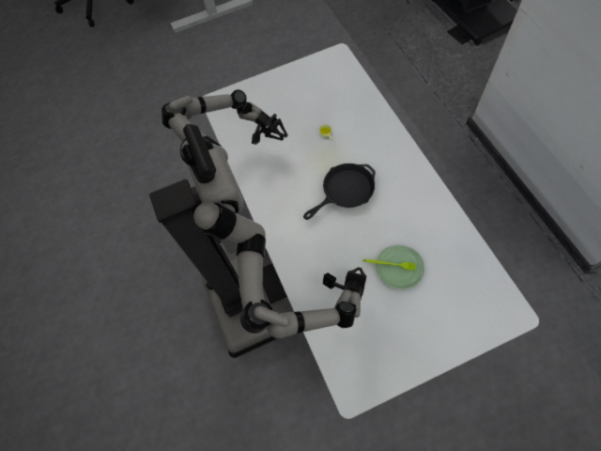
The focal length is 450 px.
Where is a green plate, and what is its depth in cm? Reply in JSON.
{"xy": [390, 274], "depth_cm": 175.6}
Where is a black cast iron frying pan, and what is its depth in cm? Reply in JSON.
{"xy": [356, 191], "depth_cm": 193.2}
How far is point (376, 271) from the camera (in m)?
1.77
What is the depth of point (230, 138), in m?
2.11
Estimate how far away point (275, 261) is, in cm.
182.0
